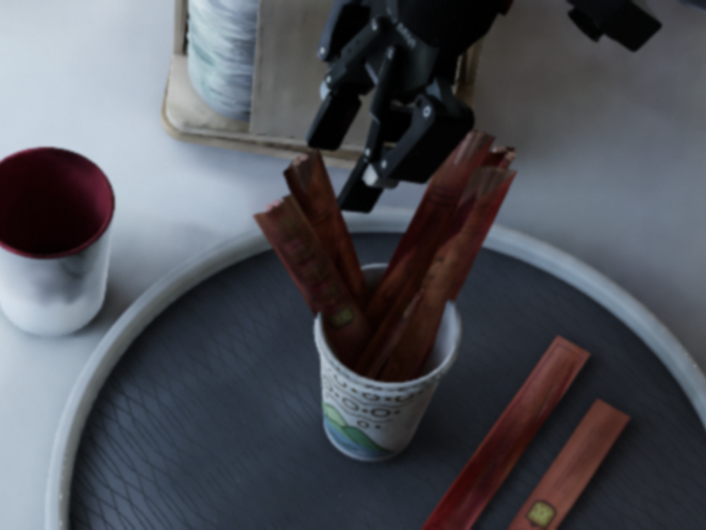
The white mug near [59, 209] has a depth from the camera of 1.4 m.
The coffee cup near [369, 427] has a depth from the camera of 1.3 m.
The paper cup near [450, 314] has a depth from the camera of 1.3 m.
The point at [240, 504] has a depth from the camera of 1.3 m.
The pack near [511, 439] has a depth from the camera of 1.4 m.
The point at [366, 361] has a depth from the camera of 1.3 m.
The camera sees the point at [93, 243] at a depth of 1.3 m.
